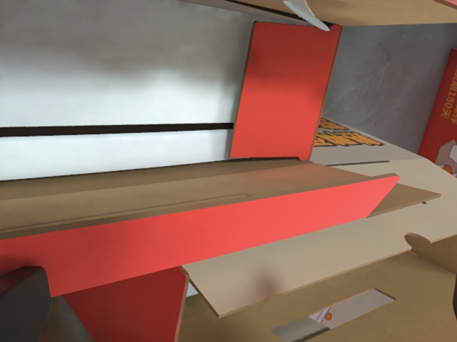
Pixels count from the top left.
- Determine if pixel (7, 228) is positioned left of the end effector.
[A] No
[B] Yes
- B
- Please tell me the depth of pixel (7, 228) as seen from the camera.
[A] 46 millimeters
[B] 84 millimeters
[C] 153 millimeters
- C
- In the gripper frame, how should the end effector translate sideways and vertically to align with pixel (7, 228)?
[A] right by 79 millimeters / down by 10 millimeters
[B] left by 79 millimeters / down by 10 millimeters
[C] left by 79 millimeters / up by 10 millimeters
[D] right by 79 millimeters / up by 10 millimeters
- B
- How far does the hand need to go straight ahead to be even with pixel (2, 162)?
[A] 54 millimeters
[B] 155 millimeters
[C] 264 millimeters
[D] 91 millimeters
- D
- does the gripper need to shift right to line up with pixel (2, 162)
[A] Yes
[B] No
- B
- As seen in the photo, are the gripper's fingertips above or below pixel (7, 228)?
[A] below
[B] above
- A
